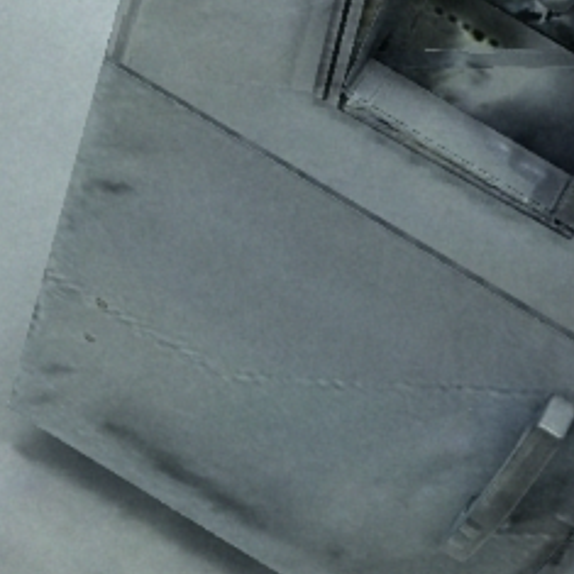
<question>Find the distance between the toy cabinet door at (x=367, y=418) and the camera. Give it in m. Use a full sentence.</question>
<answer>The z-distance from the camera to the toy cabinet door at (x=367, y=418) is 0.80 m.</answer>
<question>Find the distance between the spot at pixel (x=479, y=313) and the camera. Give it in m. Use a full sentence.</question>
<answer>The z-distance from the camera to the spot at pixel (x=479, y=313) is 0.71 m.</answer>
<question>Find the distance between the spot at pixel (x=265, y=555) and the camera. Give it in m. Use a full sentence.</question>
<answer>The z-distance from the camera to the spot at pixel (x=265, y=555) is 0.93 m.</answer>
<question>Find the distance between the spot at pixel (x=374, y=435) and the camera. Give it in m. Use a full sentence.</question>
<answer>The z-distance from the camera to the spot at pixel (x=374, y=435) is 0.80 m.</answer>
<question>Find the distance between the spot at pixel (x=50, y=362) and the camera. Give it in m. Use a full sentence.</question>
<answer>The z-distance from the camera to the spot at pixel (x=50, y=362) is 0.90 m.</answer>
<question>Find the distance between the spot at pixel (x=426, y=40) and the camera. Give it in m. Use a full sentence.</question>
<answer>The z-distance from the camera to the spot at pixel (x=426, y=40) is 0.64 m.</answer>
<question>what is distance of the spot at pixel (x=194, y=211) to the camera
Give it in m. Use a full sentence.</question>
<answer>From the look of it, the spot at pixel (x=194, y=211) is 0.75 m from the camera.</answer>
